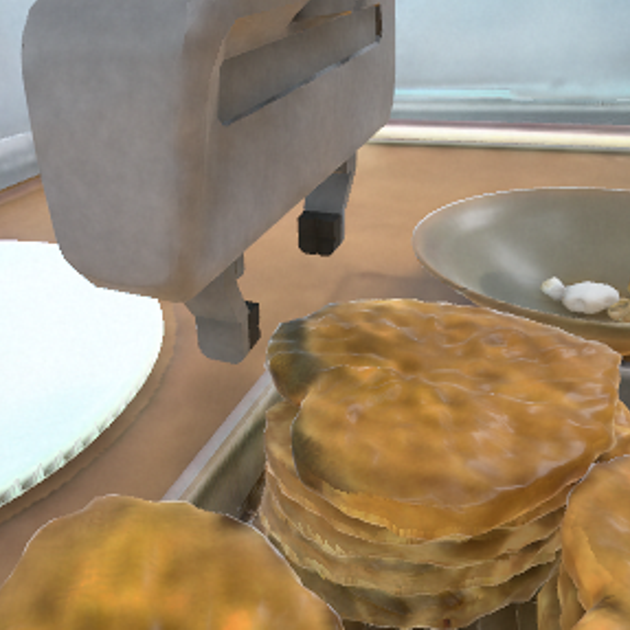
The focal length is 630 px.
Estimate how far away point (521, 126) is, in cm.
80.1
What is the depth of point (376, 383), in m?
0.227
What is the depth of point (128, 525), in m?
0.157
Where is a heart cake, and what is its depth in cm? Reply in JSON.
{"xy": [413, 407], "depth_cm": 21.2}
